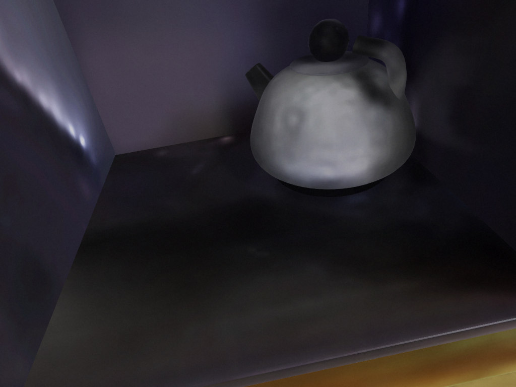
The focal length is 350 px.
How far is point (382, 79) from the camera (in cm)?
24.4
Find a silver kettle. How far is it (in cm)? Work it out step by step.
Location: (371, 112)
Edges: (250, 131), (409, 106)
Span in the image = sqrt((409 - 250)^2 + (131 - 106)^2) = 161 px
Physical span: about 11.8 cm
Depth = focal length * physical span / span in the image = 350 * 11.8 / 161 = 25.7 cm
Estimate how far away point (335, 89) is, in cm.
23.5
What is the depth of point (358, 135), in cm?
23.4
